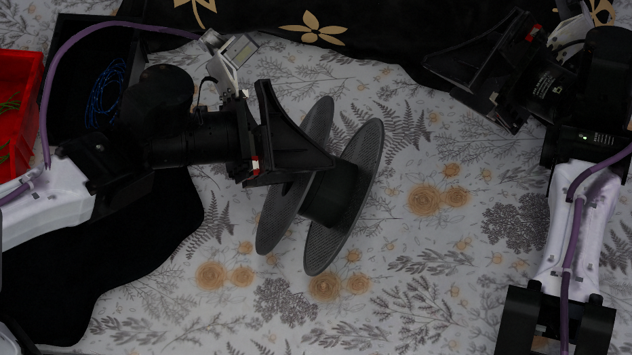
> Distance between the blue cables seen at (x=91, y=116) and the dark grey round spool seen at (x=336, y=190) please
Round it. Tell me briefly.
Around 0.4 m.
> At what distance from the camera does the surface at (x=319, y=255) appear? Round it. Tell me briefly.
It's about 1.4 m away.
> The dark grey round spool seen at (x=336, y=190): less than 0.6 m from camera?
Nope
